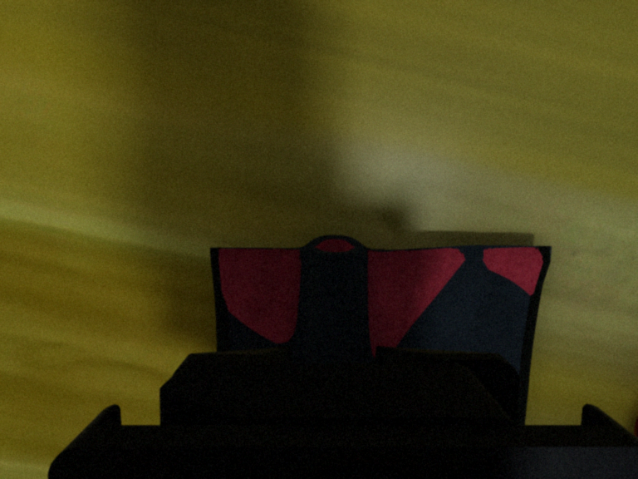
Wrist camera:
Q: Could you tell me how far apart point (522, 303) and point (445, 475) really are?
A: ~12.2 centimeters.
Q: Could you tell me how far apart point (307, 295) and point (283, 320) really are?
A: ~2.1 centimeters.
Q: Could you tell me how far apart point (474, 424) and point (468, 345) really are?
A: ~10.9 centimeters.
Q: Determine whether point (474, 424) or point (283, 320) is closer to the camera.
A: Point (474, 424).
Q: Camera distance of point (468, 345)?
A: ~16.8 centimeters.
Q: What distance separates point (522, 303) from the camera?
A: ~16.3 centimeters.
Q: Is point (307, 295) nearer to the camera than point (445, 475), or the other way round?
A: Point (445, 475).
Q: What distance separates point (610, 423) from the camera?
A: ~6.8 centimeters.
